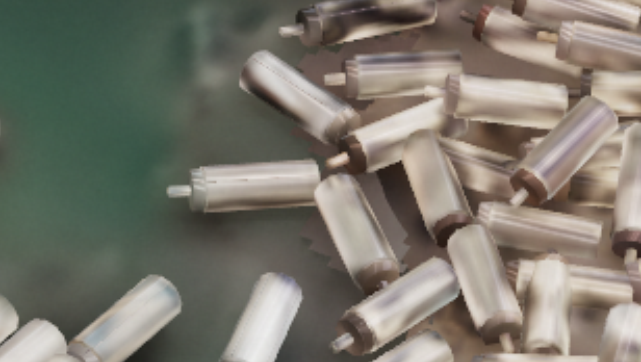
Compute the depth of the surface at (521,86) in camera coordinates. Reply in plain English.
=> The depth is 35.9 cm.
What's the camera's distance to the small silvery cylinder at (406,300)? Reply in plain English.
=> The camera is 34.2 cm from the small silvery cylinder at (406,300).
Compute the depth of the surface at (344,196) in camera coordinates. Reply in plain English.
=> Roughly 35.2 cm from the viewpoint.
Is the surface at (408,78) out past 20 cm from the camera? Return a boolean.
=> True
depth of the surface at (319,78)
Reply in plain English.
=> The surface at (319,78) sits about 37.3 cm away.
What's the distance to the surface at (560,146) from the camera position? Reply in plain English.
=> 35.2 cm from the camera.
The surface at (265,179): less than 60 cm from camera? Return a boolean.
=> True
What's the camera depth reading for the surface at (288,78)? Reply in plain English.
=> Approximately 36.6 cm.
